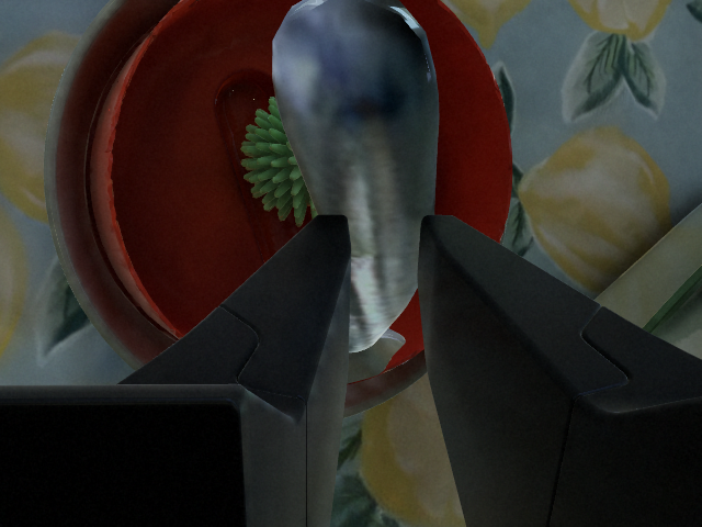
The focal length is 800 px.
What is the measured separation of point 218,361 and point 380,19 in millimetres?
35

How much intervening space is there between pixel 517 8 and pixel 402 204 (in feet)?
0.87

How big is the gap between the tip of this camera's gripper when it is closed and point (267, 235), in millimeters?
179

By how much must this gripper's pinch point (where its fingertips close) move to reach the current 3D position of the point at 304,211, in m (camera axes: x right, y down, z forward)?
(-0.018, -0.015, 0.144)

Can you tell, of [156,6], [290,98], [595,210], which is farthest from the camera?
[595,210]

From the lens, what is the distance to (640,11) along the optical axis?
1.196 feet

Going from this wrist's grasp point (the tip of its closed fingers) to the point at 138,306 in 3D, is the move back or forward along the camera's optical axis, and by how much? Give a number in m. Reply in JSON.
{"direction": "forward", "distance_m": 0.134}

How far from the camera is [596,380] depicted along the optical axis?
0.201 ft

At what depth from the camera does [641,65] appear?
0.37 meters

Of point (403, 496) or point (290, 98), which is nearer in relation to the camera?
point (290, 98)

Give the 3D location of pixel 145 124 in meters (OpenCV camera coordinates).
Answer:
(-0.065, -0.044, 0.254)

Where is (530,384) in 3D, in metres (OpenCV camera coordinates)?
(0.015, 0.010, 0.067)

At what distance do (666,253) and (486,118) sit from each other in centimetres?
14.5

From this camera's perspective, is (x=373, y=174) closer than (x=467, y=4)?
Yes

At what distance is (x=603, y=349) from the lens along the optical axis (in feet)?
0.22

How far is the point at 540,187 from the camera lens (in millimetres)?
349

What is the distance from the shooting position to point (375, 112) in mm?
84

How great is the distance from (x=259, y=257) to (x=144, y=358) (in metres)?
0.06

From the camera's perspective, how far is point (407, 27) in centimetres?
7.6

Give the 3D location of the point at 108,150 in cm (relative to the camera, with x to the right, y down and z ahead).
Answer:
(-6.1, -2.8, 20.1)

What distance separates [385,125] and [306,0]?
17 mm

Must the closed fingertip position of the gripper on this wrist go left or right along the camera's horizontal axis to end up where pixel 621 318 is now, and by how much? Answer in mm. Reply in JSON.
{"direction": "right", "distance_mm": 21}

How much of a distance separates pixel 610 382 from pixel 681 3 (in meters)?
0.36

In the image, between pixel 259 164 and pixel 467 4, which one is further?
pixel 467 4

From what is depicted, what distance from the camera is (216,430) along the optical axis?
0.112ft

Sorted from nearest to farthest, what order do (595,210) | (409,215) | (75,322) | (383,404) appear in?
(409,215) < (75,322) < (383,404) < (595,210)

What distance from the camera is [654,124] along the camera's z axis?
37.0 centimetres
